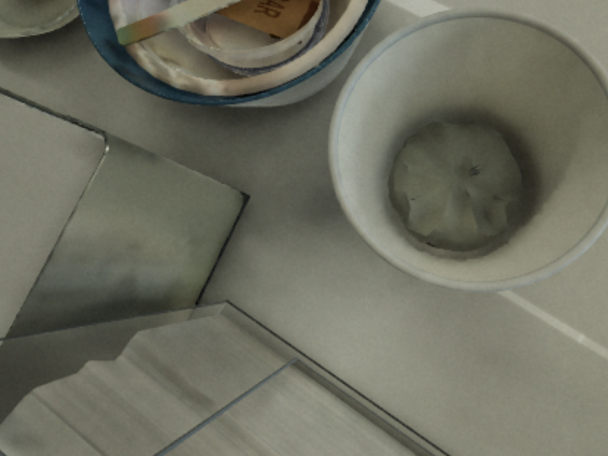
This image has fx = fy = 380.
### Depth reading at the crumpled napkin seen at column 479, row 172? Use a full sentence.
The estimated depth of the crumpled napkin seen at column 479, row 172 from the camera is 14.9 cm.

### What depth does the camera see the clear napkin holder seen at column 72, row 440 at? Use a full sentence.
The range from the camera to the clear napkin holder seen at column 72, row 440 is 11.1 cm.

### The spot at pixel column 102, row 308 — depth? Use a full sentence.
Relative to the camera, the spot at pixel column 102, row 308 sits at a depth of 19.1 cm.

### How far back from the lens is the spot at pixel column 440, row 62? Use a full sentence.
By my estimate, the spot at pixel column 440, row 62 is 13.0 cm from the camera.

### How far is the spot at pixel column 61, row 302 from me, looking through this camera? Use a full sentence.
The z-distance from the camera to the spot at pixel column 61, row 302 is 17.1 cm.

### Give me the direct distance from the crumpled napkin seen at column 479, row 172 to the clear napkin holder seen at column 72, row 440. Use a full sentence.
The distance from the crumpled napkin seen at column 479, row 172 to the clear napkin holder seen at column 72, row 440 is 15.5 cm.

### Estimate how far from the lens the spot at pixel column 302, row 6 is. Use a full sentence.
Seen from the camera, the spot at pixel column 302, row 6 lies at a depth of 22.4 cm.

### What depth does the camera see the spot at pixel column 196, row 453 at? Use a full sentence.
From where the picture was taken, the spot at pixel column 196, row 453 is about 14.4 cm away.

